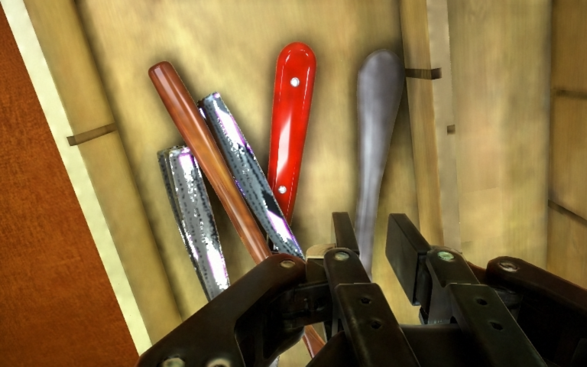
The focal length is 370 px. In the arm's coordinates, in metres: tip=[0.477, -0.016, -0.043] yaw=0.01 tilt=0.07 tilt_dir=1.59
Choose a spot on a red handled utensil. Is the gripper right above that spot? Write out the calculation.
Red handled utensil: at (291, 134)
Spot straight below the gripper: (359, 220)
Error right in the picture ≈ -0.035 m
Error up in the picture ≈ 0.043 m
Picture right, in the arm's axes = (cos(yaw), sin(yaw)) = (cos(0.01), sin(0.01)) = (1.000, 0.010)
Picture up, in the arm's axes = (-sin(yaw), cos(yaw)) = (-0.010, 1.000)
Move = error right * picture right + error up * picture up = -0.035 * (1.000, 0.010) + 0.043 * (-0.010, 1.000) = (-0.035, 0.043) m
Target = tip + move = (0.477, -0.016) + (-0.035, 0.043) = (0.442, 0.027) m
Length of the move = sqrt((-0.035)^2 + 0.043^2) = 0.055 m
Lined up (within 0.02 m)? 0.055 >= 0.02, so no
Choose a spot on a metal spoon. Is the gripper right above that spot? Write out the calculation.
Metal spoon: at (192, 179)
Spot straight below the gripper: (359, 220)
Error right in the picture ≈ -0.081 m
Error up in the picture ≈ 0.023 m
Picture right, in the arm's axes = (cos(yaw), sin(yaw)) = (cos(0.01), sin(0.01)) = (1.000, 0.010)
Picture up, in the arm's axes = (-sin(yaw), cos(yaw)) = (-0.010, 1.000)
Move = error right * picture right + error up * picture up = -0.081 * (1.000, 0.010) + 0.023 * (-0.010, 1.000) = (-0.081, 0.022) m
Target = tip + move = (0.477, -0.016) + (-0.081, 0.022) = (0.396, 0.006) m
Length of the move = sqrt((-0.081)^2 + 0.022^2) = 0.084 m
Lined up (within 0.02 m)? 0.084 >= 0.02, so no
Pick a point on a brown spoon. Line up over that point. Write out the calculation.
Brown spoon: at (179, 108)
Spot straight below the gripper: (359, 220)
Error right in the picture ≈ -0.083 m
Error up in the picture ≈ 0.055 m
Picture right, in the arm's axes = (cos(yaw), sin(yaw)) = (cos(0.01), sin(0.01)) = (1.000, 0.010)
Picture up, in the arm's axes = (-sin(yaw), cos(yaw)) = (-0.010, 1.000)
Move = error right * picture right + error up * picture up = -0.083 * (1.000, 0.010) + 0.055 * (-0.010, 1.000) = (-0.084, 0.054) m
Target = tip + move = (0.477, -0.016) + (-0.084, 0.054) = (0.393, 0.038) m
Length of the move = sqrt((-0.084)^2 + 0.054^2) = 0.100 m
Lined up already (within 0.02 m)? 0.100 >= 0.02, so no
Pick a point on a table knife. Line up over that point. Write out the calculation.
Table knife: at (385, 90)
Spot straight below the gripper: (359, 220)
Error right in the picture ≈ 0.007 m
Error up in the picture ≈ 0.064 m
Picture right, in the arm's axes = (cos(yaw), sin(yaw)) = (cos(0.01), sin(0.01)) = (1.000, 0.010)
Picture up, in the arm's axes = (-sin(yaw), cos(yaw)) = (-0.010, 1.000)
Move = error right * picture right + error up * picture up = 0.007 * (1.000, 0.010) + 0.064 * (-0.010, 1.000) = (0.006, 0.064) m
Target = tip + move = (0.477, -0.016) + (0.006, 0.064) = (0.483, 0.048) m
Length of the move = sqrt(0.006^2 + 0.064^2) = 0.064 m
Lined up already (within 0.02 m)? 0.064 >= 0.02, so no
